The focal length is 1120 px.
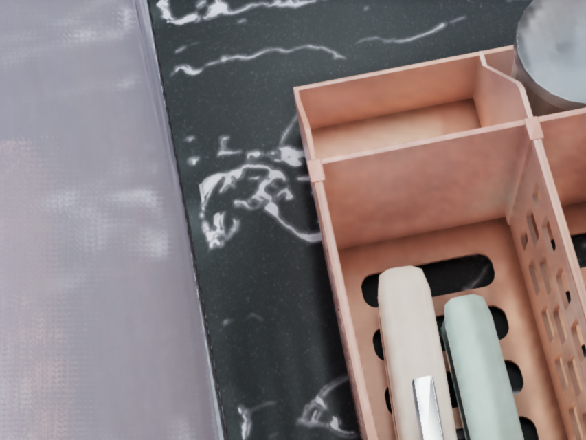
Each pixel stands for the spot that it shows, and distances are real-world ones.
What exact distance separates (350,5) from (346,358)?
0.177 meters

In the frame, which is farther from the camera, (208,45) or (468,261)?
(208,45)

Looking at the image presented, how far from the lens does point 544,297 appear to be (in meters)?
0.440

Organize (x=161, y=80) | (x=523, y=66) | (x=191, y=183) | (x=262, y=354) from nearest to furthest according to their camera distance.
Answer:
(x=523, y=66), (x=262, y=354), (x=191, y=183), (x=161, y=80)

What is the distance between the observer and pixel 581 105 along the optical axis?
1.357 ft

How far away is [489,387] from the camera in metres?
0.431

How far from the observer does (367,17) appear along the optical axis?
0.537 metres

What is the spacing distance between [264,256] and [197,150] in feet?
0.202

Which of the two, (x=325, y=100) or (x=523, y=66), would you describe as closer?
(x=523, y=66)

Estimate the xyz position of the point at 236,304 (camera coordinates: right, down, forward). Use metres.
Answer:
(-0.024, 0.037, 0.486)

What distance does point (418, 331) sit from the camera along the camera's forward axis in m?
0.428

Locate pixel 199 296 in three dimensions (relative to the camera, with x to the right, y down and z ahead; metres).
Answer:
(-0.042, 0.035, 0.508)

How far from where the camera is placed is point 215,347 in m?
0.479

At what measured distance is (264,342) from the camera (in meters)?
0.479

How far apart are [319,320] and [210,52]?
0.475ft

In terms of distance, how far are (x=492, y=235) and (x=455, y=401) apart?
74 mm

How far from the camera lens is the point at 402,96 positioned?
0.499 m
